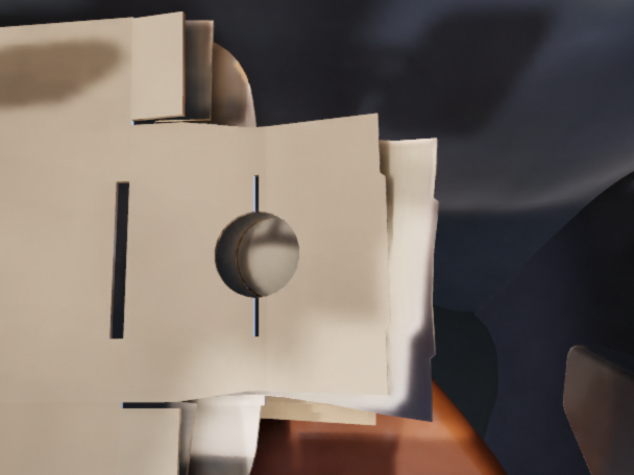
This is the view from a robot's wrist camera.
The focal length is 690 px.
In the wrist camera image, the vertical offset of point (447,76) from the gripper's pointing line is 41 mm up.
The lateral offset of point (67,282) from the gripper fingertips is 56 mm to the left.
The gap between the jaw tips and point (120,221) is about 97 mm.
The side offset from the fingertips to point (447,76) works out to 74 mm to the right.
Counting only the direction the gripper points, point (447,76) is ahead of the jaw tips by 232 mm.
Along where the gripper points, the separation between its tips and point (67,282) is 74 mm.
